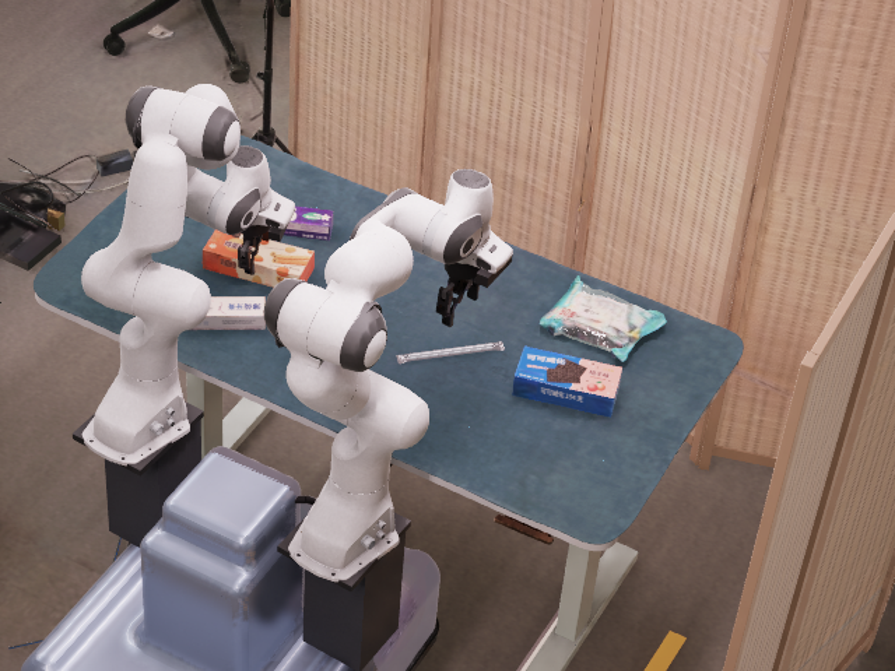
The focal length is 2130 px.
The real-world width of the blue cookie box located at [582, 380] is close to 0.11 m.
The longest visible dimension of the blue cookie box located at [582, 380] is 0.21 m.
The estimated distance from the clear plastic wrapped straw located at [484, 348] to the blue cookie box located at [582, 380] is 0.24 m.
